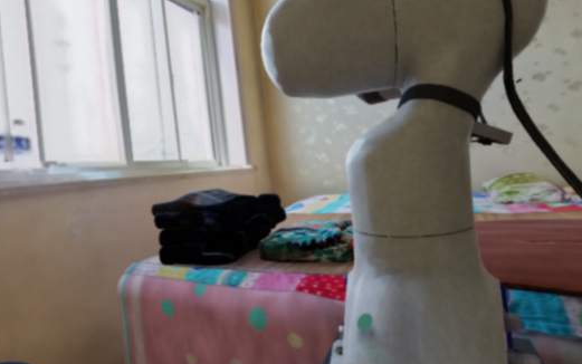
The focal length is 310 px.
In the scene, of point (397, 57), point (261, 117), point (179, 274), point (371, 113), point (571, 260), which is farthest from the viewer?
point (261, 117)

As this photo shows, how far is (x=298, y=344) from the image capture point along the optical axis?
0.570 meters

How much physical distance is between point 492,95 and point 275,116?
135.2 centimetres

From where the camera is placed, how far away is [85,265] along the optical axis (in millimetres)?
1082

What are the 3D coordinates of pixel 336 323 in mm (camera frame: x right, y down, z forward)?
(76, 239, 538)

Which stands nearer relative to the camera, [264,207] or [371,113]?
[264,207]

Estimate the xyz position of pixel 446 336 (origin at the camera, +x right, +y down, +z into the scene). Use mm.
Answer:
(104, 104, 218)

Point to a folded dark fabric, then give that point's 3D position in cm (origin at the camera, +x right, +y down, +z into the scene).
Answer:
(202,200), at (-24.0, 4.9, 82.5)

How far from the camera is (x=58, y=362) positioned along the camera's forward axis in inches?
39.00

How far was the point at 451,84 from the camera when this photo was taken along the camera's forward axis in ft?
0.813

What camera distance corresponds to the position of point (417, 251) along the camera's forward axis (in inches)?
10.18

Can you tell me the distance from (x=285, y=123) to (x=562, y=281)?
6.353 feet

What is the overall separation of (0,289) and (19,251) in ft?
0.357

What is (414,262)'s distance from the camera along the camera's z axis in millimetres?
258

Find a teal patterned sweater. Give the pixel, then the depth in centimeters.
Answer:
(332,246), 69.3 centimeters

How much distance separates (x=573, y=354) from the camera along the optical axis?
41.5 cm

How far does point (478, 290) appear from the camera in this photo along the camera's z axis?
9.79 inches

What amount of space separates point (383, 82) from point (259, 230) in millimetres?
703

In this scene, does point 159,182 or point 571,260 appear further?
point 159,182
